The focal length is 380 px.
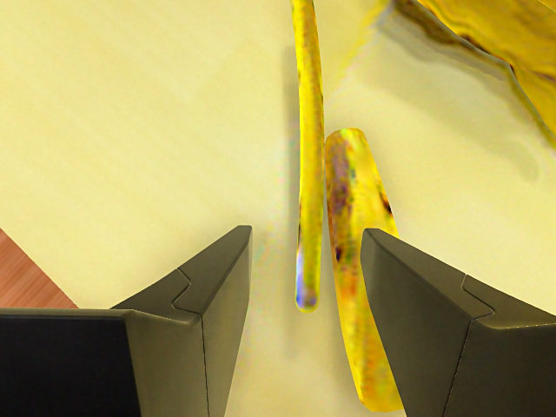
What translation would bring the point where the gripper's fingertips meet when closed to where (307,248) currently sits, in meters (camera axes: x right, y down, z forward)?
(0.000, 0.000, -0.007)

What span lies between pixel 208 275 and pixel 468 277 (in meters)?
0.050

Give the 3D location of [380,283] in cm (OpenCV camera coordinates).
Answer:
(2.5, 1.8, 9.1)

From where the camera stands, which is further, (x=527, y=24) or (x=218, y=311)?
(x=527, y=24)

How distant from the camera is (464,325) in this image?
0.195 ft

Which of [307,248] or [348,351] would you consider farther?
[348,351]

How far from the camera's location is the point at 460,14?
4.94 inches

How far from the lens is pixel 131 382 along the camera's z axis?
0.037m

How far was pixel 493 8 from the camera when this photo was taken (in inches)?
4.98

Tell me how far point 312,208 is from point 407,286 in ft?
0.113

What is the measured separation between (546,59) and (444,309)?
0.113 metres

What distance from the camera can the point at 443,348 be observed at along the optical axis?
0.215 ft

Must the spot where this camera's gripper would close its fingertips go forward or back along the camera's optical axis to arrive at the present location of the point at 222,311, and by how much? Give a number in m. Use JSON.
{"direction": "back", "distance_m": 0.039}

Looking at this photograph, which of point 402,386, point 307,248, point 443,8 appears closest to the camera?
point 402,386

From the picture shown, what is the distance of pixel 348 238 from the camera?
126 mm

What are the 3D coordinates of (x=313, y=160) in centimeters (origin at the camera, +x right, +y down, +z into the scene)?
(1.0, -1.3, 10.4)

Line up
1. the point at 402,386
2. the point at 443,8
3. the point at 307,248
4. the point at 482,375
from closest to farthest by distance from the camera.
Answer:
the point at 482,375 → the point at 402,386 → the point at 307,248 → the point at 443,8

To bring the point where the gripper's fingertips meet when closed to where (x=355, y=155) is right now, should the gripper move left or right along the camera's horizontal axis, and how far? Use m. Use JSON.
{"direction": "right", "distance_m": 0.018}

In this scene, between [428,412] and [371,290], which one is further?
[371,290]

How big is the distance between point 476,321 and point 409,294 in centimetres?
2.0

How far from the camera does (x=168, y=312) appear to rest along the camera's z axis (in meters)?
0.058

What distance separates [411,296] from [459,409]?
2.1 centimetres

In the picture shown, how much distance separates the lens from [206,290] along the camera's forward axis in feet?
0.214

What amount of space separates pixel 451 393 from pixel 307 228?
2.03 inches

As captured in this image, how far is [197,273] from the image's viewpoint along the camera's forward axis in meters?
0.072

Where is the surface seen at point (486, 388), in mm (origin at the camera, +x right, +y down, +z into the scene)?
(30, 26, 55)

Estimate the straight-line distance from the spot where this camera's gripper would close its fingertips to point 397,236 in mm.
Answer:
38
